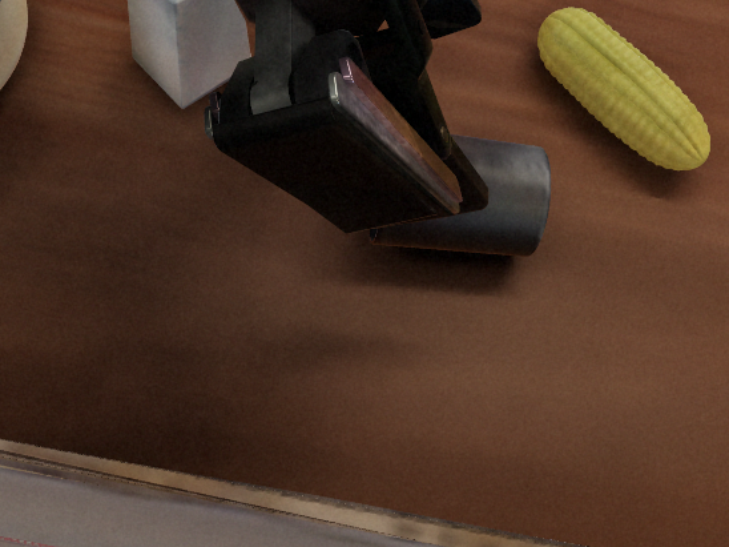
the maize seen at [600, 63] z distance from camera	33.3 cm
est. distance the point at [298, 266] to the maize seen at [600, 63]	15.2 cm
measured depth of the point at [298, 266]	31.3 cm
